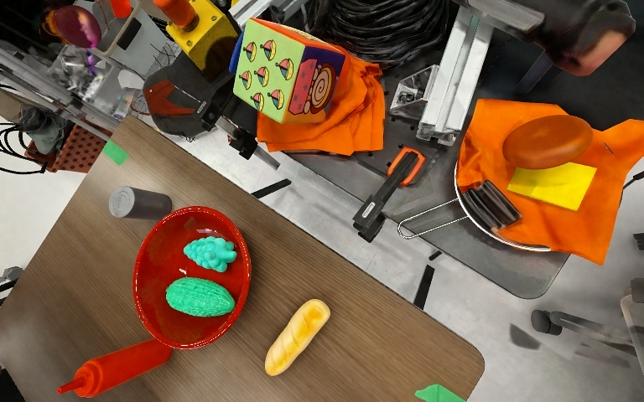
Which one is less deep in the scene, the green toy bitter gourd at (213, 299) or the colourful cloth cube at (272, 73)? Answer in JSON.
=> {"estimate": "colourful cloth cube"}
Which one is less deep in the scene, the spot at (284, 20) or the yellow bread roll at (313, 322)? Answer in JSON.
=> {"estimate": "yellow bread roll at (313, 322)"}
Which one is less deep in the scene, the coiled black cable at (335, 37) or the bar clamp at (363, 221)? Answer in JSON.
=> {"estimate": "bar clamp"}
